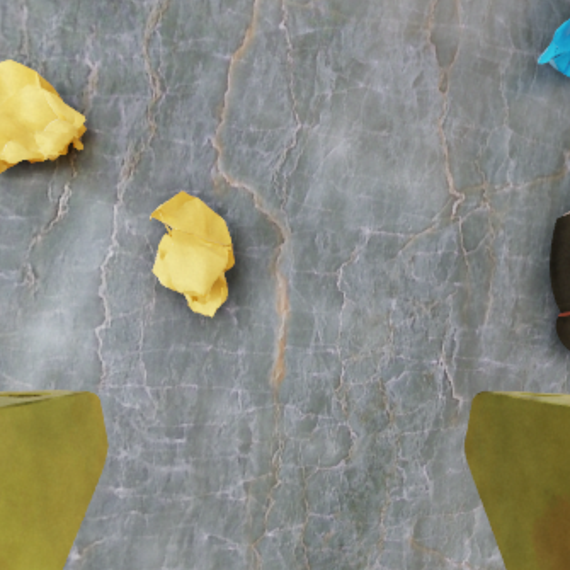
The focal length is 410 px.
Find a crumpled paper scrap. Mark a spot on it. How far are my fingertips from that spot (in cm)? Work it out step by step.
Where the fingertips would meet: pixel (291, 418), depth ≈ 8.2 cm
Crumpled paper scrap: pixel (208, 257), depth ≈ 17.5 cm
Forward = object depth - fingertip depth = 17.5 - 8.2 = 9.3 cm
Right of the fingertips ≈ -3.7 cm
Down from the fingertips ≈ -5.2 cm
Straight-line distance = √(forward² + right² + down²) = √(9.3² + (-3.7)² + (-5.2)²) = 11.3 cm
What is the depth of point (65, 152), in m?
0.189
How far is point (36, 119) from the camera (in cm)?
17.7
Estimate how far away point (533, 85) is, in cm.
21.9
